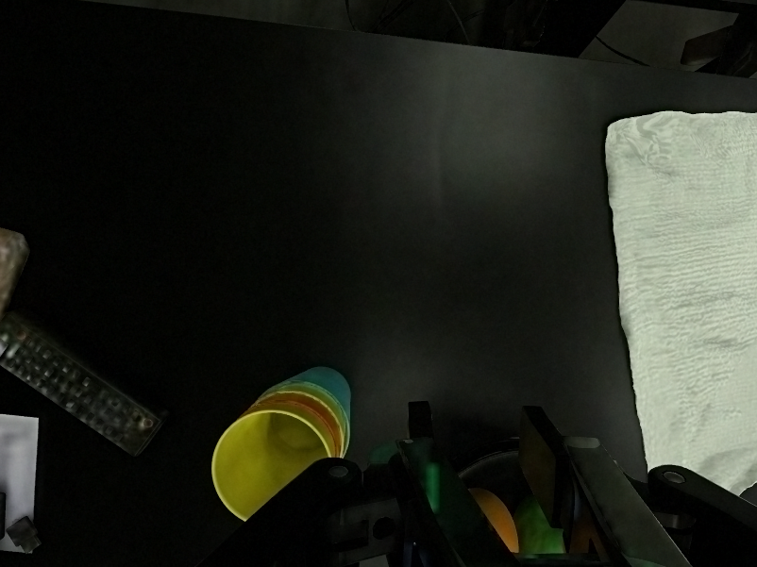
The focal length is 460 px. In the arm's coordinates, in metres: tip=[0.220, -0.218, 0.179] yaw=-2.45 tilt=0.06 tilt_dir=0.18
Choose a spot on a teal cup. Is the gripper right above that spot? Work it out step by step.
Teal cup: pixel (326, 378)
Going straight down, the gripper lands at: (442, 312)
Gap right in the image ≈ -0.096 m
Gap up in the image ≈ -0.052 m
Image right, in the arm's axes = (cos(yaw), sin(yaw)) = (cos(-2.45), sin(-2.45)) = (-0.770, -0.638)
Image up, in the arm's axes = (-sin(yaw), cos(yaw)) = (0.638, -0.770)
Move = gap right * image right + gap up * image up = -0.096 * (-0.770, -0.638) + (-0.052) * (0.638, -0.770) = (0.041, 0.101) m
New position = tip + move = (0.220, -0.218) + (0.041, 0.101) = (0.261, -0.117) m
Distance to move = sqrt(0.041^2 + 0.101^2) = 0.109 m
Lined up (within 0.02 m)? 0.109 >= 0.02, so no
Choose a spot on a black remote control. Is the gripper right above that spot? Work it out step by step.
Black remote control: pixel (37, 357)
Going straight down, the gripper lands at: (442, 312)
Gap right in the image ≈ -0.364 m
Gap up in the image ≈ -0.054 m
Image right, in the arm's axes = (cos(yaw), sin(yaw)) = (cos(-2.45), sin(-2.45)) = (-0.770, -0.638)
Image up, in the arm's axes = (-sin(yaw), cos(yaw)) = (0.638, -0.770)
Move = gap right * image right + gap up * image up = -0.364 * (-0.770, -0.638) + (-0.054) * (0.638, -0.770) = (0.246, 0.274) m
New position = tip + move = (0.220, -0.218) + (0.246, 0.274) = (0.466, 0.056) m
Distance to move = sqrt(0.246^2 + 0.274^2) = 0.368 m
Lined up (within 0.02 m)? 0.368 >= 0.02, so no
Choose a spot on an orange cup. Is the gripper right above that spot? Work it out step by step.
Orange cup: pixel (323, 411)
Going straight down, the gripper lands at: (442, 312)
Gap right in the image ≈ -0.086 m
Gap up in the image ≈ -0.056 m
Image right, in the arm's axes = (cos(yaw), sin(yaw)) = (cos(-2.45), sin(-2.45)) = (-0.770, -0.638)
Image up, in the arm's axes = (-sin(yaw), cos(yaw)) = (0.638, -0.770)
Move = gap right * image right + gap up * image up = -0.086 * (-0.770, -0.638) + (-0.056) * (0.638, -0.770) = (0.030, 0.098) m
New position = tip + move = (0.220, -0.218) + (0.030, 0.098) = (0.250, -0.120) m
Distance to move = sqrt(0.030^2 + 0.098^2) = 0.102 m
Lined up (within 0.02 m)? 0.102 >= 0.02, so no
